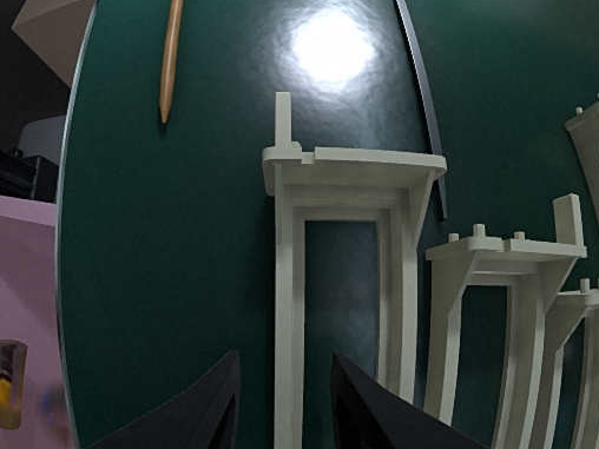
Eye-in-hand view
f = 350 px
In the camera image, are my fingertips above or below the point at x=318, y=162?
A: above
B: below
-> B
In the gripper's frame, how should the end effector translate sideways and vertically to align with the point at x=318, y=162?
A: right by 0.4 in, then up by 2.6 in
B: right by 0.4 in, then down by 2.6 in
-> A
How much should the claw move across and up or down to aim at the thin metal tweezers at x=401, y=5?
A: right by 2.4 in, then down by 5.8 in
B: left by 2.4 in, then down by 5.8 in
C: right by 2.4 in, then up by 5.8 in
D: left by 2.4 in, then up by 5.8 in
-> C
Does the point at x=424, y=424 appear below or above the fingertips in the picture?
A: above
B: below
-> B
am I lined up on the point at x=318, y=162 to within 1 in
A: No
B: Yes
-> A
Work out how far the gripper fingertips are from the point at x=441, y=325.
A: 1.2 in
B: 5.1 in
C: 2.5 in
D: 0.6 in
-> C
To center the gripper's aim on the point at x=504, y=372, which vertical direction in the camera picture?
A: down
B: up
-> A
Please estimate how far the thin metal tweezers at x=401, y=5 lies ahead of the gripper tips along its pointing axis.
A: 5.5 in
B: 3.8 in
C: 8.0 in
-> B
